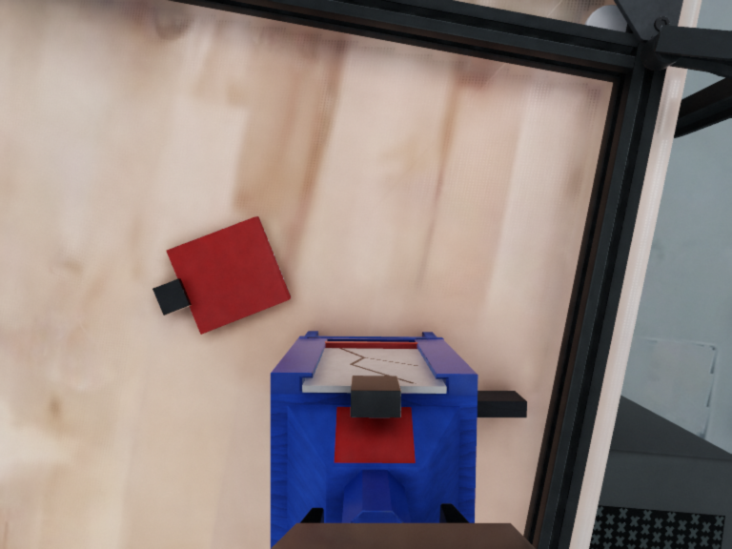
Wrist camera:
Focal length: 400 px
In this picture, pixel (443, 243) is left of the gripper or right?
right
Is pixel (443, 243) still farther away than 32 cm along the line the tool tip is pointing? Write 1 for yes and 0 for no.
0
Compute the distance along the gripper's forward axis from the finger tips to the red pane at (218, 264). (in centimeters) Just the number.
12.2
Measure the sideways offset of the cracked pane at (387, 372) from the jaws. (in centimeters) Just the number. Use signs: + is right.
0.5
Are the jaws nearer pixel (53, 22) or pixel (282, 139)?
pixel (282, 139)
